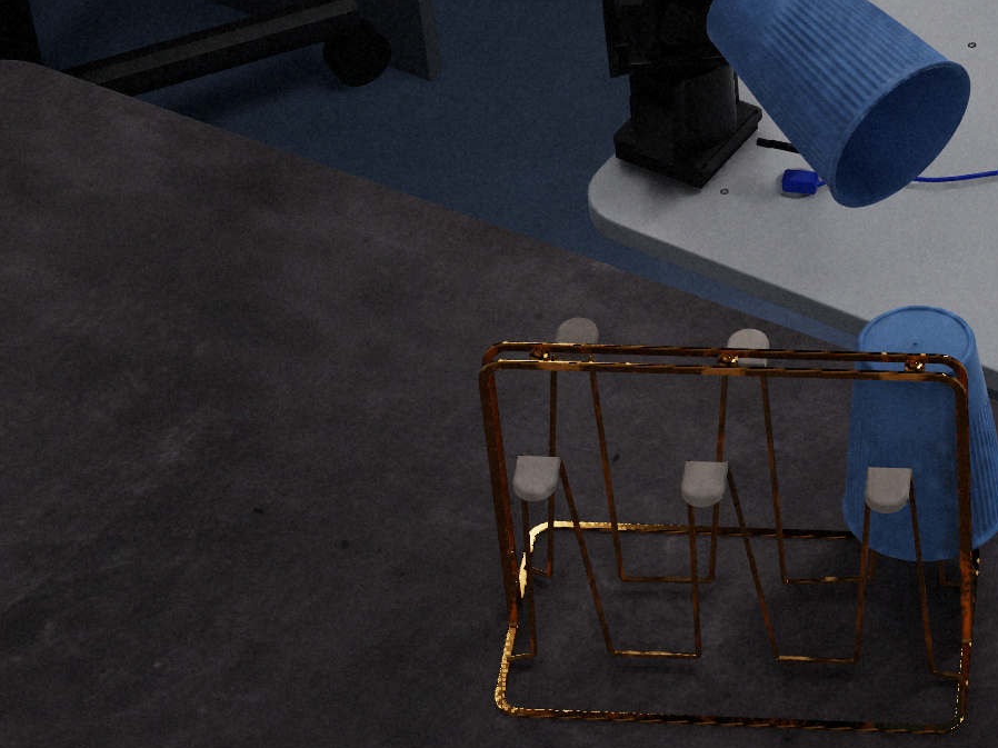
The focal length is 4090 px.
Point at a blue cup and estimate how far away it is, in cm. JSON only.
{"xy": [899, 121], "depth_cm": 189.8}
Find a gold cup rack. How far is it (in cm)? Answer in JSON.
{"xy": [531, 487], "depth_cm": 195.0}
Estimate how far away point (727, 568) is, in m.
2.11
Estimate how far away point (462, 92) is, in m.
3.62
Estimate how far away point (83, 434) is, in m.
2.21
